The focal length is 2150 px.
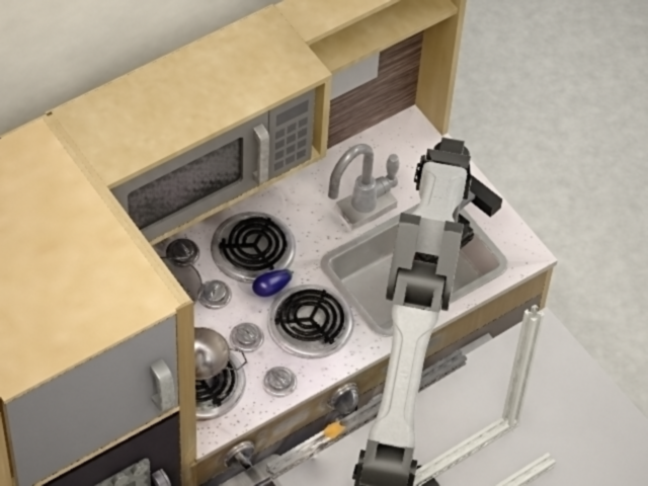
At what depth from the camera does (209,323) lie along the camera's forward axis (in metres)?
3.359

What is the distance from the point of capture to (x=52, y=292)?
2874 mm

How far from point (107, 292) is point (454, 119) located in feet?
5.319

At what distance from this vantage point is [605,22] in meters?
4.533

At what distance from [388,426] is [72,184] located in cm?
55.5

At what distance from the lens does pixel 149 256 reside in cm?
291.3

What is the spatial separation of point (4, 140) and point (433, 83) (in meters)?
0.815

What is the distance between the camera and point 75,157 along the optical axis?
3.003 m

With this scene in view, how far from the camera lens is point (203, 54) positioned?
122.74 inches

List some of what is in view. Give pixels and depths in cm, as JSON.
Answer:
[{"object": "silver metal bowl", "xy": [213, 349], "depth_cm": 330.4}, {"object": "freezer door", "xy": [148, 375], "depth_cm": 295.0}, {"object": "purple eggplant", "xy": [263, 281], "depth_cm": 336.2}, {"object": "tap spout", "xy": [366, 164], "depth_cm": 338.7}, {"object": "microwave door", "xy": [188, 172], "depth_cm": 308.6}]

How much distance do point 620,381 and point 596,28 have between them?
86.2cm

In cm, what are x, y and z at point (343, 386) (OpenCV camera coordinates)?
(3.1, 22.2, 333.8)

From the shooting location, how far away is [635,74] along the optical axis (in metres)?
4.456

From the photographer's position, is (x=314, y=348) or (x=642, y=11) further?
(x=642, y=11)

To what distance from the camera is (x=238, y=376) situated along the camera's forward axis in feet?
10.806

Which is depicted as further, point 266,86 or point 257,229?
point 257,229

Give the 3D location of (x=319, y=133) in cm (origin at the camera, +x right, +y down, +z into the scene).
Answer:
(-0.7, -16.4, 321.7)
